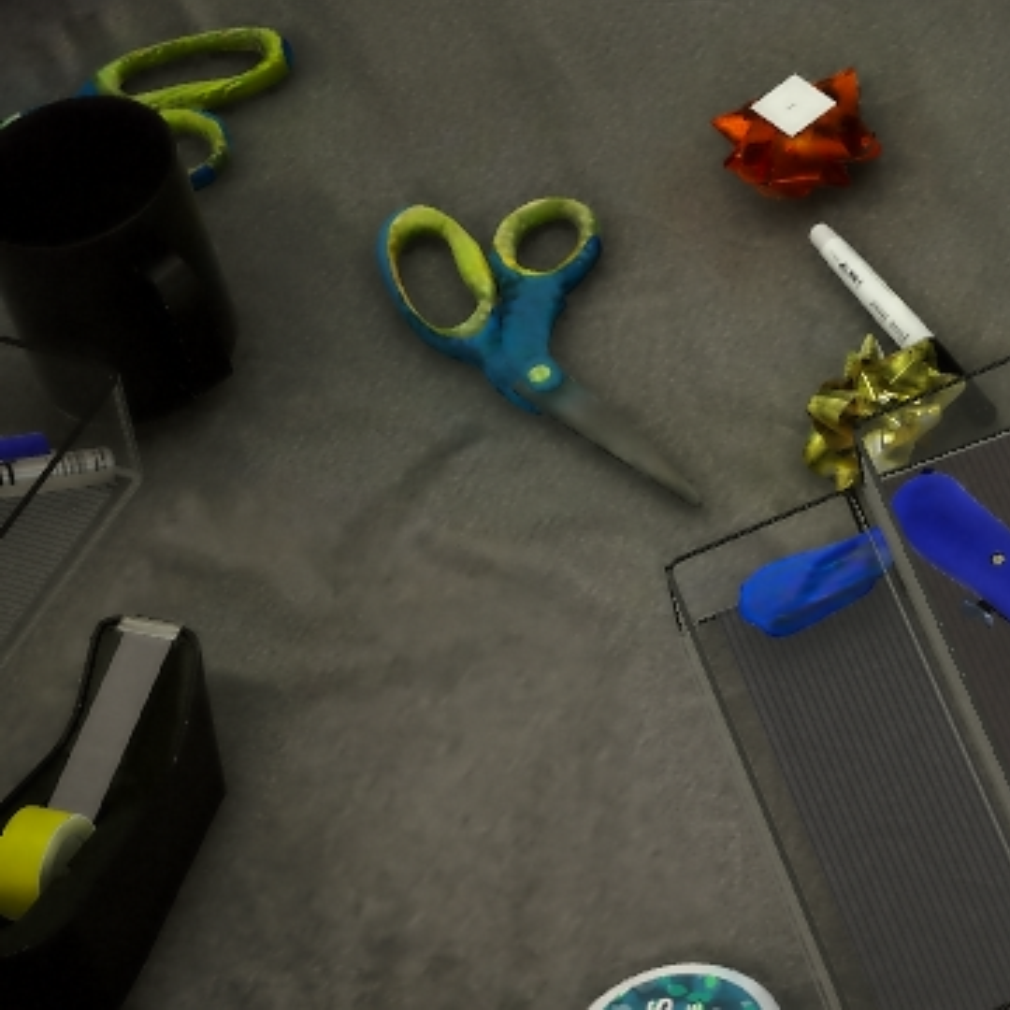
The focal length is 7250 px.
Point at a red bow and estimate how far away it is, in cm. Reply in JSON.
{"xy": [820, 130], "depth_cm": 274.6}
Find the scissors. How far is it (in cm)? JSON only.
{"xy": [542, 382], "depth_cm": 270.4}
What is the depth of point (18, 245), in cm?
267.1
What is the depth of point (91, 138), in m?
2.73
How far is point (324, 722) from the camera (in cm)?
261.8
